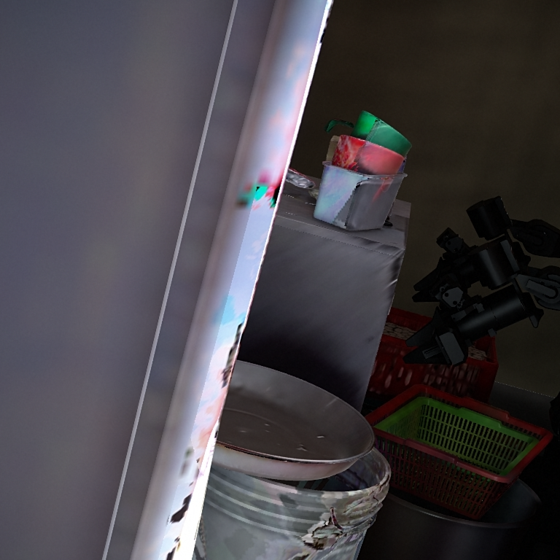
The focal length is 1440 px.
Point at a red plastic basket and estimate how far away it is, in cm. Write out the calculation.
Pixel: (501, 488)
Endpoints: (366, 415), (519, 476)
Size in pixels = √((519 - 366)² + (476 - 415)²) = 165 px
Actual size ≈ 27.2 cm
Depth = focal length × actual size / size in pixels = 1440 × 27.2 / 165 = 237.4 cm
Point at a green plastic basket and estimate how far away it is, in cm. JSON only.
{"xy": [404, 416], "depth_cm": 252.4}
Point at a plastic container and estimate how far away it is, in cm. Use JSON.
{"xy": [338, 184], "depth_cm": 223.0}
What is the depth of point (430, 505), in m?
2.65
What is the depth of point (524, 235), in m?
2.62
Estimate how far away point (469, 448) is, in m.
2.60
